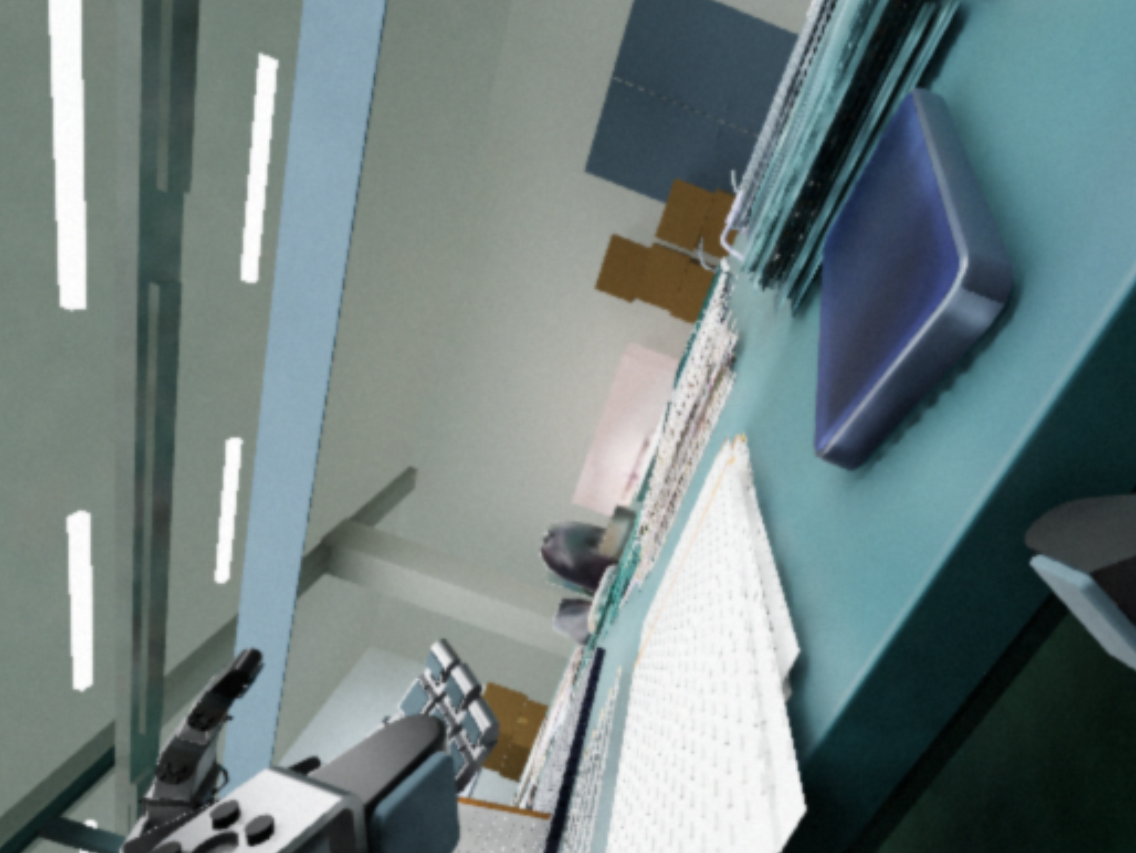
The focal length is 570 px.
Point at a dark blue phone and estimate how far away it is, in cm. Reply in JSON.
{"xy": [935, 270], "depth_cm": 15.1}
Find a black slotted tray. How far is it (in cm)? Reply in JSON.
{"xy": [564, 772], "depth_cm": 59.4}
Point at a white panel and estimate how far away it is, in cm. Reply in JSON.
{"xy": [717, 781], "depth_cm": 17.2}
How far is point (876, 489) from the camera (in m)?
0.174
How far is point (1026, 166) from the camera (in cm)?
15.7
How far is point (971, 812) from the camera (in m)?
1.017
